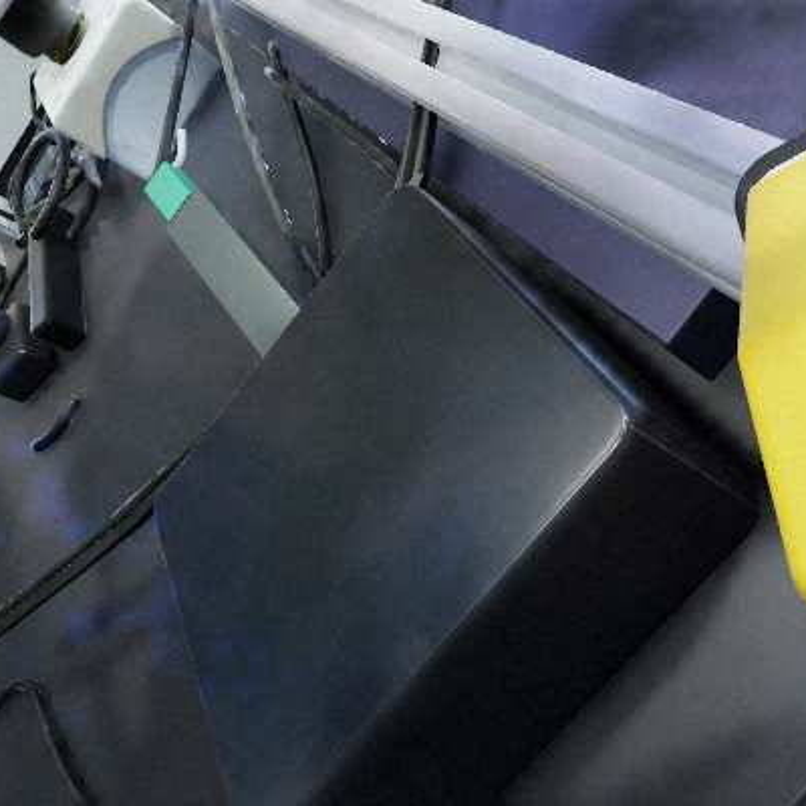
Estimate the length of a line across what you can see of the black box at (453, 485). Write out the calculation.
Actual size: about 11.8 cm
Edges: (213, 737), (598, 334)
Apparent size = sqrt((598 - 213)^2 + (737 - 334)^2) = 557 px
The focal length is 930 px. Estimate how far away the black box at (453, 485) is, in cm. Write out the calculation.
Depth = focal length * actual size / apparent size = 930 * 11.8 / 557 = 19.7 cm
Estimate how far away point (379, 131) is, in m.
0.31
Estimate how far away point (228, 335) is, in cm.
37.6
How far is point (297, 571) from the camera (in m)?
0.20
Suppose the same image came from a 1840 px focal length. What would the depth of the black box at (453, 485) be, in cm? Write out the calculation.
Depth = focal length * actual size / apparent size = 1840 * 11.8 / 557 = 39.0 cm
